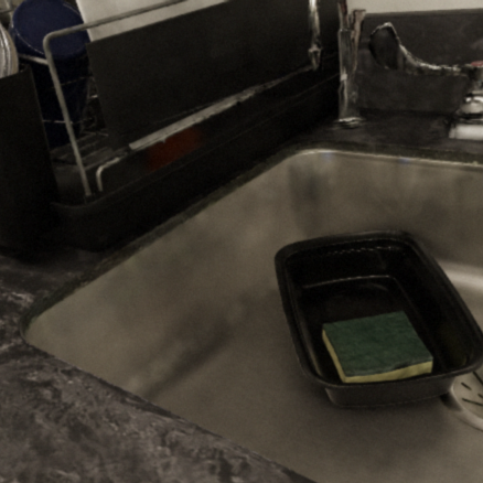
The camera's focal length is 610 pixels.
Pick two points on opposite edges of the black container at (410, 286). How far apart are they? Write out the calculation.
True span ≈ 15.7 cm
Edge pixels: (290, 334), (463, 299)
Span in pixels = sqrt((463 - 290)^2 + (334 - 299)^2) = 177 px
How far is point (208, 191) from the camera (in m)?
0.572
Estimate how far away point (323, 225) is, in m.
0.707
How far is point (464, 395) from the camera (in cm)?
51.9
